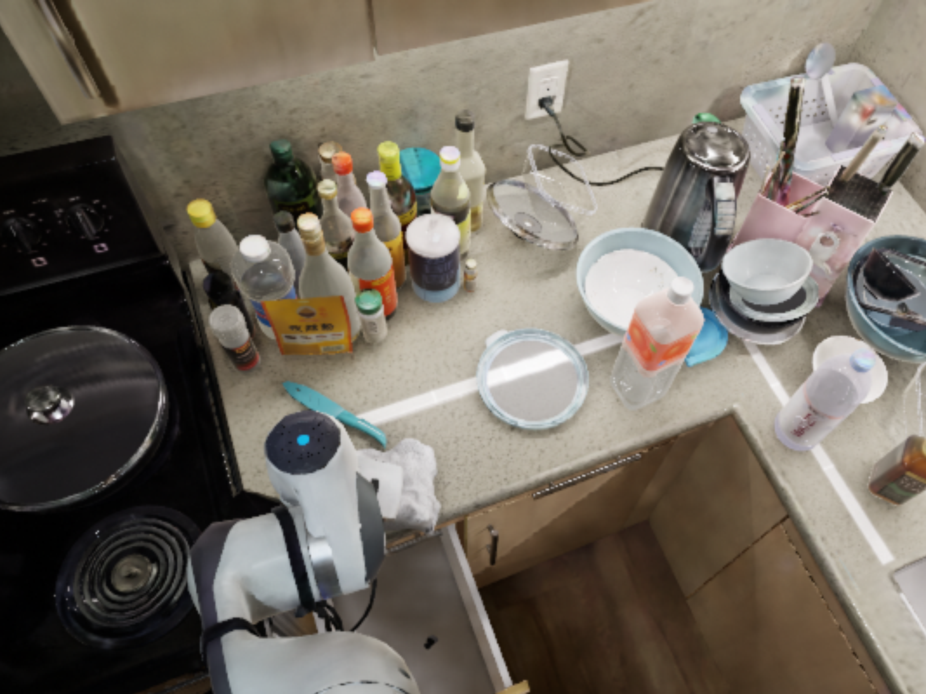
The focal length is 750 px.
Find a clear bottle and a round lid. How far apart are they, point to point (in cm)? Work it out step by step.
Clear bottle: pixel (661, 348), depth ~ 107.8 cm
Round lid: pixel (525, 392), depth ~ 125.8 cm
Gap in the image plane ~ 21.4 cm
Depth gap = 125.8 - 107.8 = 18.0 cm
Distance = sqrt(gap in the image plane**2 + depth gap**2) = sqrt(21.4**2 + 18.0**2) = 28.0 cm
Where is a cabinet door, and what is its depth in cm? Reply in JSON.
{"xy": [770, 593], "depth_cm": 142.6}
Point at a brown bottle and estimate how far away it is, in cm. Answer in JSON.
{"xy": [892, 484], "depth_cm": 118.1}
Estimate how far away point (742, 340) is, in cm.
136.0
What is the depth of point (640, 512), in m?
1.844
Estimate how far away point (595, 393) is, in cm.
127.3
